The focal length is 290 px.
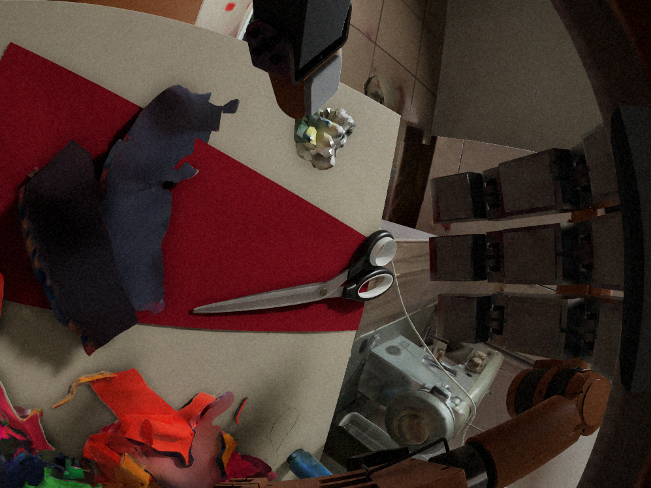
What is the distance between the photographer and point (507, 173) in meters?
0.135

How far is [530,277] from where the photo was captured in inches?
4.90

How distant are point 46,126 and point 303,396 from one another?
0.377m

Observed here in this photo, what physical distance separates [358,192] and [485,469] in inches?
10.70

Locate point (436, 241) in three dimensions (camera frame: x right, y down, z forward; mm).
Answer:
(70, -2, 173)

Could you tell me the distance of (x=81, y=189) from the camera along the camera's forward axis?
0.341 ft

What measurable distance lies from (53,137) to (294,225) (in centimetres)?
19.4

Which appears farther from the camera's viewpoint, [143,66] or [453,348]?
[453,348]

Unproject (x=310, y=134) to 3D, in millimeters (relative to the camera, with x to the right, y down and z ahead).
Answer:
(-12, -85, 215)

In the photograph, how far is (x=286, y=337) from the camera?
28.3 cm

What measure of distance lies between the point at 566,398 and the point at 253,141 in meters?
0.317

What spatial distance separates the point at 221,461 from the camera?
0.245 metres

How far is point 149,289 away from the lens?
0.487ft

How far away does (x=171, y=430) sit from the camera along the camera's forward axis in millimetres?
185

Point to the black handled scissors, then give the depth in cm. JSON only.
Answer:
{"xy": [366, 249], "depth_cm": 31.6}

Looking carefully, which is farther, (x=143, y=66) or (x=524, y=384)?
(x=524, y=384)

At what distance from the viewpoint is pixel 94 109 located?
113 mm

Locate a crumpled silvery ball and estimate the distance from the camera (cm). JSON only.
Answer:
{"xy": [318, 141], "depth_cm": 21.7}

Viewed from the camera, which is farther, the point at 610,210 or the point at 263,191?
the point at 610,210
